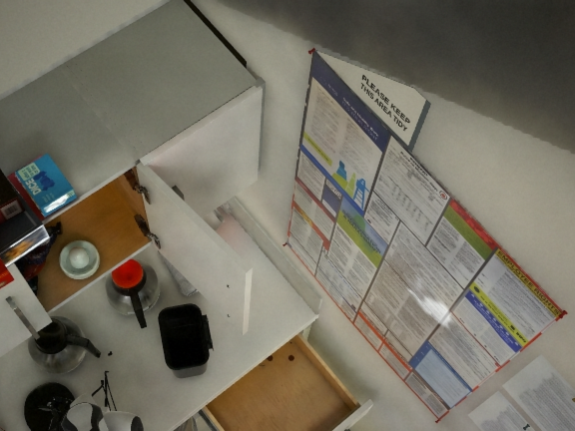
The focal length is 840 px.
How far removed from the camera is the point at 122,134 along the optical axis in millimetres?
1822

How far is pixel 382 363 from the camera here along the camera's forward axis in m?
2.41

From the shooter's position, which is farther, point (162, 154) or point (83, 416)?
point (83, 416)

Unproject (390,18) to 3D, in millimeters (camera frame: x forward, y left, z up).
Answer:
(1330, -164, 313)

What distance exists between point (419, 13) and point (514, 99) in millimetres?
198

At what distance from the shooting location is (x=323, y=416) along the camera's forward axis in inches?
105.72

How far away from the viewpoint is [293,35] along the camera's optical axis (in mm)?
1645

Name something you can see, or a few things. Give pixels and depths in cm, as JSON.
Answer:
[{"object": "open cupboard door", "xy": [210, 259], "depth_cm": 185.8}, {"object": "dark game box", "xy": [3, 207], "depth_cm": 159.2}, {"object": "white cabinet", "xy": [207, 174], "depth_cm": 205.1}, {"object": "steel coffee pot", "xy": [138, 295], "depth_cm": 246.7}, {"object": "round pale green disc", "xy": [83, 255], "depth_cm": 210.8}, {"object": "black bin", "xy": [188, 335], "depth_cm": 259.6}]

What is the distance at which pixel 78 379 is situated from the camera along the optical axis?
2526 mm

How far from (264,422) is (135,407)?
0.42 meters

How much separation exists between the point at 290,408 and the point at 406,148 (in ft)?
4.55

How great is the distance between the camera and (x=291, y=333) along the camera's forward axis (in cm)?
262.3

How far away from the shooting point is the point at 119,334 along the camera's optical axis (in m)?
2.59

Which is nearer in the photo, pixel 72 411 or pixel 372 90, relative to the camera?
pixel 372 90

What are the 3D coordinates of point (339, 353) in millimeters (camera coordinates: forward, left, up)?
(2724, -171, -450)

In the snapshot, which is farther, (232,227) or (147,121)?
(232,227)

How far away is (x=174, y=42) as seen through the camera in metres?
1.93

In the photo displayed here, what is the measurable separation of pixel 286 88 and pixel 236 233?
1.00 meters
